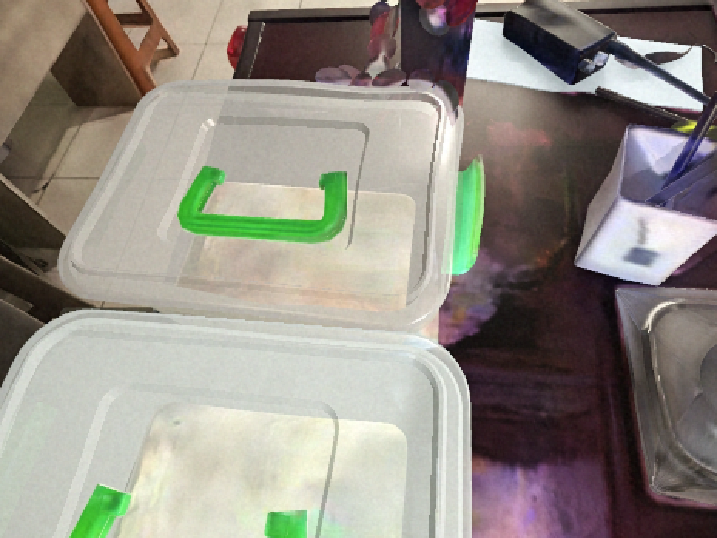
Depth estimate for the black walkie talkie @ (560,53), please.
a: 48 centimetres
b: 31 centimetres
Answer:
a
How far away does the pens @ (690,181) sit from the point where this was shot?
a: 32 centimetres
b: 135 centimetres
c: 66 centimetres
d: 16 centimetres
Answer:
a
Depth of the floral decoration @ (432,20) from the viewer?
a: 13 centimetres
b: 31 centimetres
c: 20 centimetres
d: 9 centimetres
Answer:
b
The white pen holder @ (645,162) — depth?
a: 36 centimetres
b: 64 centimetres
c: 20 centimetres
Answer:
a
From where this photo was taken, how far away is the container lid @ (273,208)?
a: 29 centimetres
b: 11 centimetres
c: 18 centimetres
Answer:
a
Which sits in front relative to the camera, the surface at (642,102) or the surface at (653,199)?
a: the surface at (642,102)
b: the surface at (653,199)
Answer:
b
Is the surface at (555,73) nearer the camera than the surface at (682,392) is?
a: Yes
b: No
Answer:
b
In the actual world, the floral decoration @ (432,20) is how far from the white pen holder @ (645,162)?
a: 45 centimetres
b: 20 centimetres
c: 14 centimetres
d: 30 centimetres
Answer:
b
